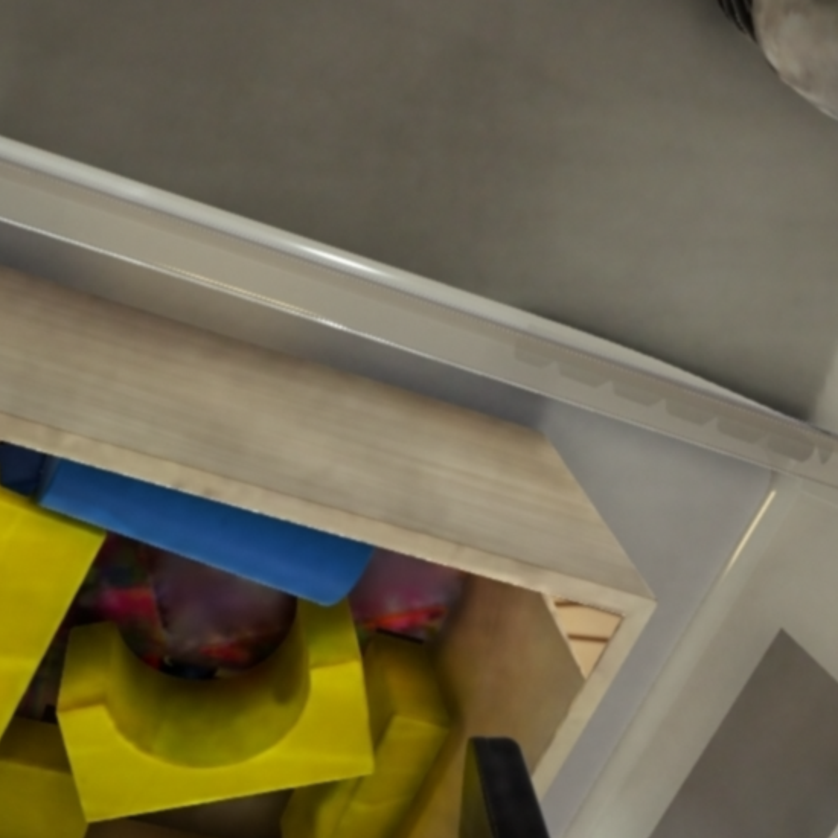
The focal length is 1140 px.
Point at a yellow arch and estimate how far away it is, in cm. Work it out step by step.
Position in the image: (192, 742)
Opposite edges: (61, 728), (363, 676)
Span in the image = sqrt((363 - 61)^2 + (728 - 676)^2) = 306 px
Real span: about 6.0 cm
Depth = focal length * real span / span in the image = 1140 * 6.0 / 306 = 22.4 cm
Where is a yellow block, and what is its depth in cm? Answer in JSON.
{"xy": [11, 604], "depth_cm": 21.9}
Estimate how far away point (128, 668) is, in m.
0.24
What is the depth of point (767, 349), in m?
0.25
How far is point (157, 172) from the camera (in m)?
0.22
